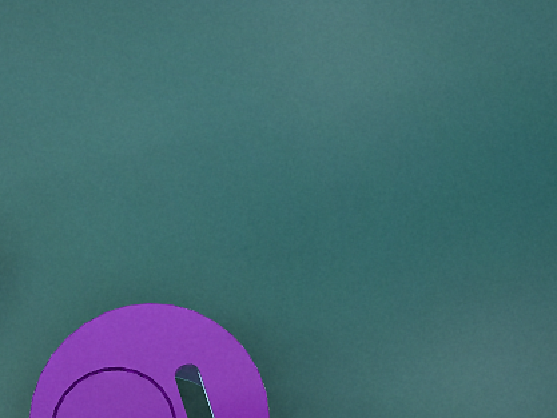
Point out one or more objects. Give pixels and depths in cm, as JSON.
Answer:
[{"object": "purple cap", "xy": [100, 370], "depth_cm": 12.1}]

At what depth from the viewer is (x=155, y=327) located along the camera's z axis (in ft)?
0.403

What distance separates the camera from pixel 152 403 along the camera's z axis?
12.0 cm

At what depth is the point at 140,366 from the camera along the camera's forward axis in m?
0.121

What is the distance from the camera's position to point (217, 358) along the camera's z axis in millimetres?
122

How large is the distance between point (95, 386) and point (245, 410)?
1.7 cm

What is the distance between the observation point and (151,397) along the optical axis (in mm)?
120

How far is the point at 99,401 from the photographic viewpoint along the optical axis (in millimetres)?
119

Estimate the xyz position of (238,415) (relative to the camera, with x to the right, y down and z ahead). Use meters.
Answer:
(-0.005, 0.023, 0.120)

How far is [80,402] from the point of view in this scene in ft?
0.391

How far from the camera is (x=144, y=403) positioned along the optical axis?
12.0cm

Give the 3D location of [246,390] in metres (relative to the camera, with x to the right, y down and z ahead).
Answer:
(-0.004, 0.021, 0.121)
